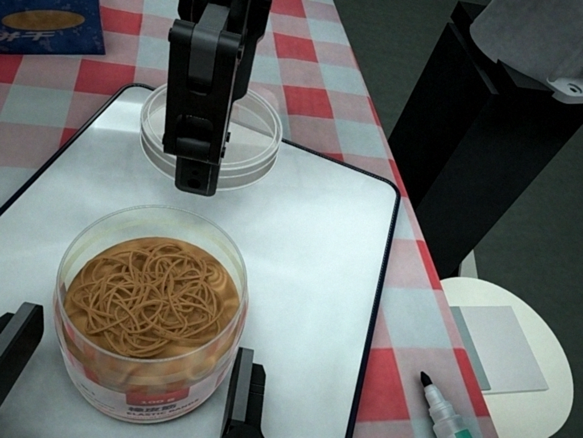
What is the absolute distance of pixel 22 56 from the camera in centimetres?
37.6

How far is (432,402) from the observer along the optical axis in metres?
0.26

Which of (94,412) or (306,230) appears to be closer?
(94,412)

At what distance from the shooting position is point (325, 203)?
1.128 ft

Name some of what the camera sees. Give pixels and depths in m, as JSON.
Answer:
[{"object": "clear plastic jar", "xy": [142, 288], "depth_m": 0.215}, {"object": "green marker", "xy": [446, 430], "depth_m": 0.251}]

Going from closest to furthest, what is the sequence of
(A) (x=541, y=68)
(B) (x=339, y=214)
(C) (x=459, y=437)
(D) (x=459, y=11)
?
(C) (x=459, y=437) < (B) (x=339, y=214) < (A) (x=541, y=68) < (D) (x=459, y=11)

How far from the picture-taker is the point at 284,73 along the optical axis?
44.4cm

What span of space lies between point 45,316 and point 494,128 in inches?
19.43

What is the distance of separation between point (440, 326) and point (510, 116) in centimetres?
33.3

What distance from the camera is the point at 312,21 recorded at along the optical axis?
0.52 m

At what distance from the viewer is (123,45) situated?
412 mm

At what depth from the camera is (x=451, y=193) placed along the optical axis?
0.64 meters

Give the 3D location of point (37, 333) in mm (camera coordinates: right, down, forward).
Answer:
(-109, 49, 209)

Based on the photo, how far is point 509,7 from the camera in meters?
0.51

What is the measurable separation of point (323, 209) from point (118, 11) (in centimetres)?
27.5

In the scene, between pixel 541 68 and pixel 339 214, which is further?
pixel 541 68

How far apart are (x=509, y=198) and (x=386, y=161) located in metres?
0.35

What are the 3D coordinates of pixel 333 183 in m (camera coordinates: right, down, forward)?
(0.031, -0.026, 0.359)
